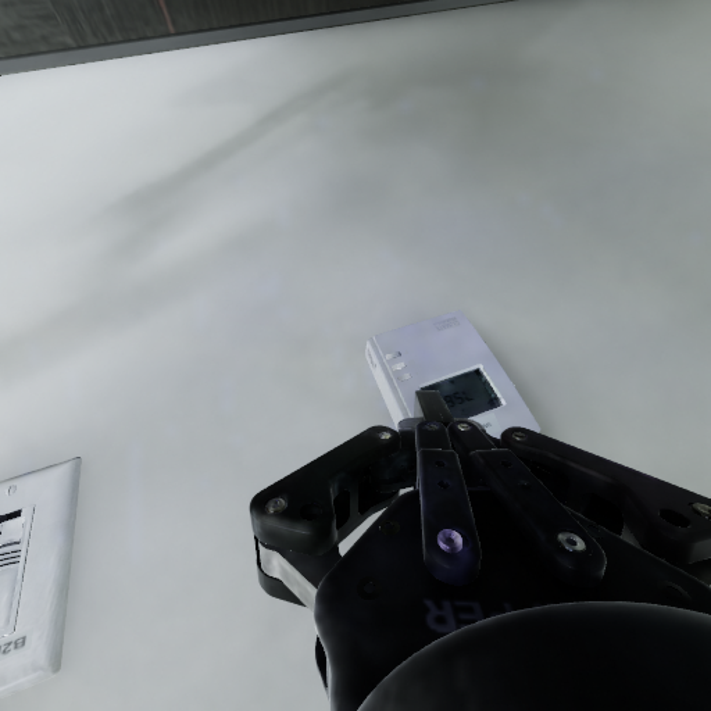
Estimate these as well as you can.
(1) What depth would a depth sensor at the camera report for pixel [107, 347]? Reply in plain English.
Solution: The range from the camera to pixel [107, 347] is 285 millimetres.
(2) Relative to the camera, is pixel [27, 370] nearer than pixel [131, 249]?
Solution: yep
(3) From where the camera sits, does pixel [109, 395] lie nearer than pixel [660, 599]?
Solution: nope
